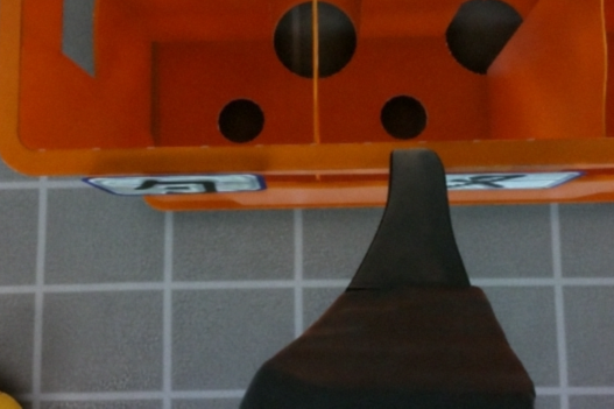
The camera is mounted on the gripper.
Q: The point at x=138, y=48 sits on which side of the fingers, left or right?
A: left
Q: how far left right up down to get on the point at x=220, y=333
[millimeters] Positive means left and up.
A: 82, -127
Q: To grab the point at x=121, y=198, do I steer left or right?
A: left
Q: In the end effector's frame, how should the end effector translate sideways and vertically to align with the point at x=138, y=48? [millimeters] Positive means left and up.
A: 110, -33
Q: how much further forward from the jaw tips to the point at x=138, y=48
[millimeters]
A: 145
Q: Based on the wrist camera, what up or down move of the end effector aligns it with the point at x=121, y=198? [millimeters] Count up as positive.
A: -89
